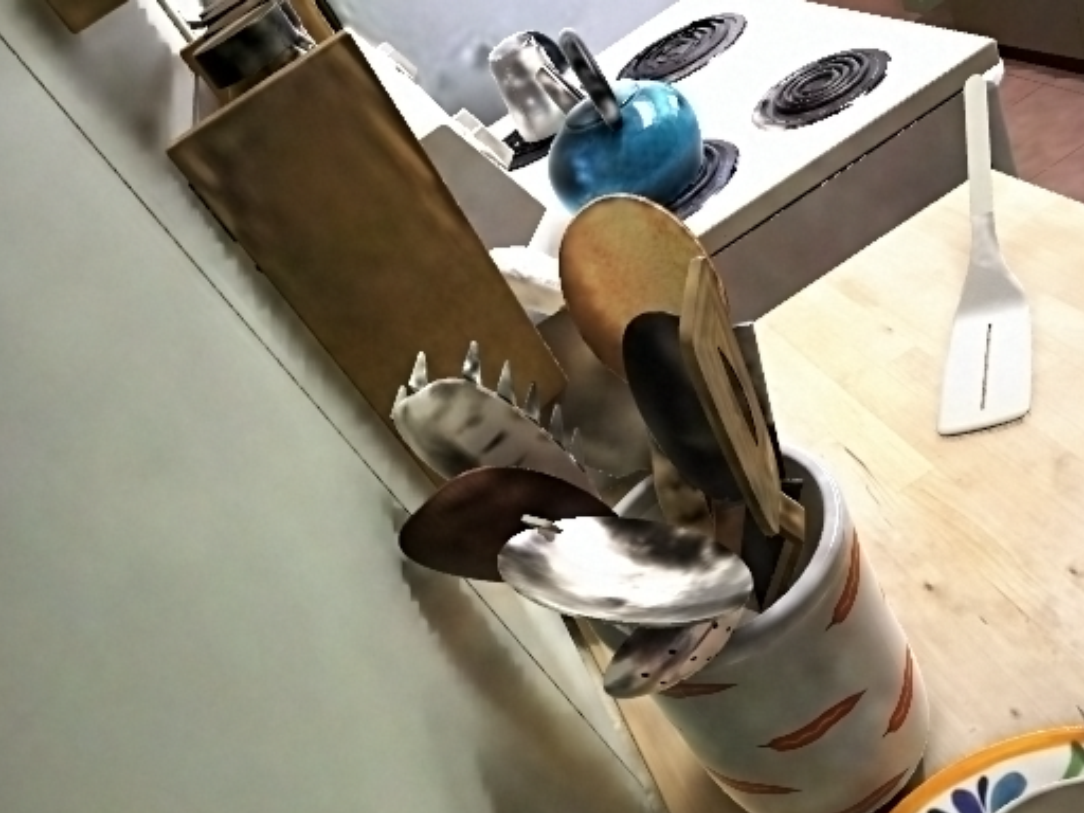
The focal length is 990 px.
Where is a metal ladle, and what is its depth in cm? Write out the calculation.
Pixel: (587, 555)
Edges: (497, 568), (751, 574)
Size in pixels = √((751 - 497)² + (574 - 568)²) = 254 px
Actual size ≈ 8.3 cm
Distance from the camera = focal length · actual size / size in pixels = 990 · 8.3 / 254 = 32.4 cm
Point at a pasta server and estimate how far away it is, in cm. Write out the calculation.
Pixel: (452, 443)
Edges: (408, 381), (594, 485)
Size in pixels = √((594 - 408)² + (485 - 381)²) = 213 px
Actual size ≈ 9.5 cm
Distance from the camera = focal length · actual size / size in pixels = 990 · 9.5 / 213 = 44.2 cm
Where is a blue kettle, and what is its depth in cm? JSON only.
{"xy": [634, 153], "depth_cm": 109.8}
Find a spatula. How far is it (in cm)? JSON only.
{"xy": [1013, 365], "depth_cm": 72.1}
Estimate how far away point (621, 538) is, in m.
0.36
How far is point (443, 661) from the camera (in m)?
0.36
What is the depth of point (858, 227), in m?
1.16
